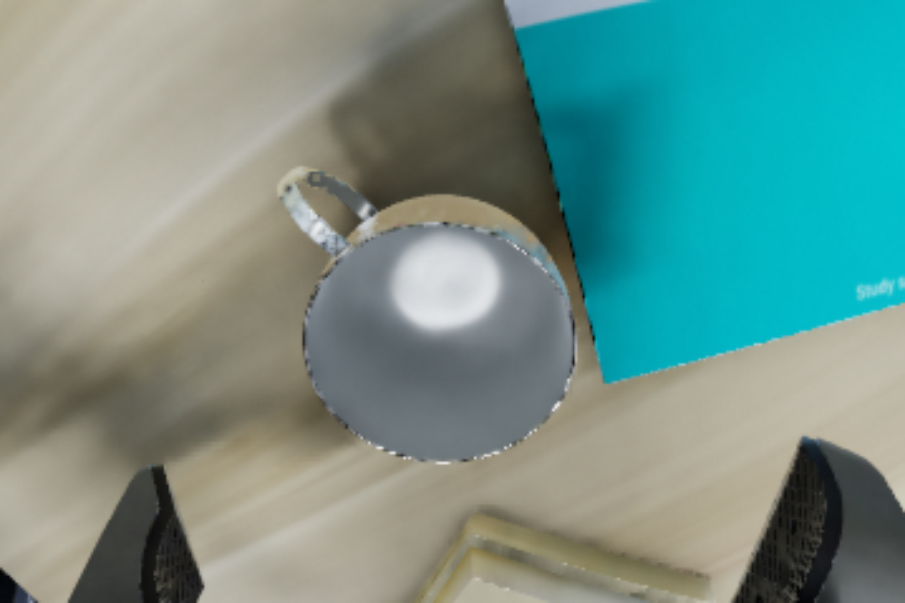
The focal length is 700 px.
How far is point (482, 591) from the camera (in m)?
0.279
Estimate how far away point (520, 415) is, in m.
0.225
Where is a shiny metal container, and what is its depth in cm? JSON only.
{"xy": [470, 377], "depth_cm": 25.3}
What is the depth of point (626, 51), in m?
0.197
